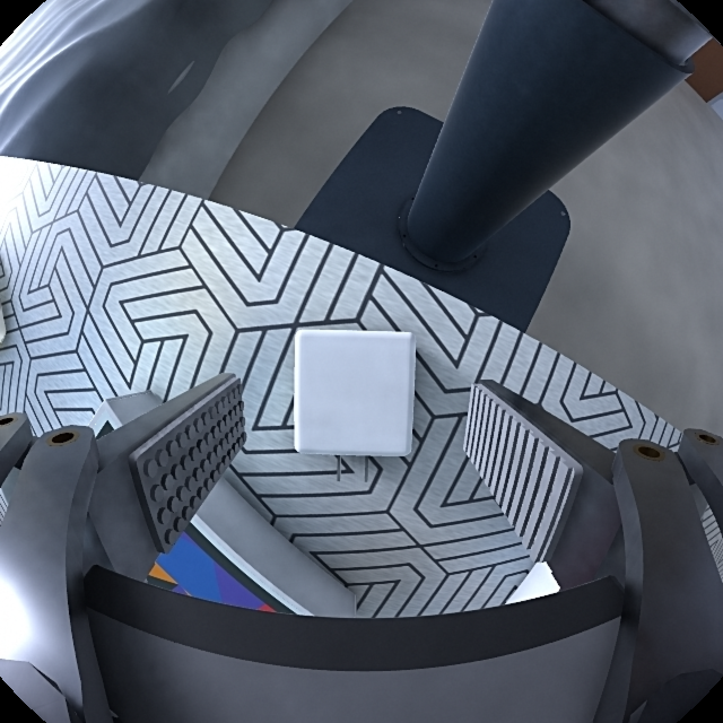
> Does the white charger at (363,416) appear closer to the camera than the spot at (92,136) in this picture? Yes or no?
yes
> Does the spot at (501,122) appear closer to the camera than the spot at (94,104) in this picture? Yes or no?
yes
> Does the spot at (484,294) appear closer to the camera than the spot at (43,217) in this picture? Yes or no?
no
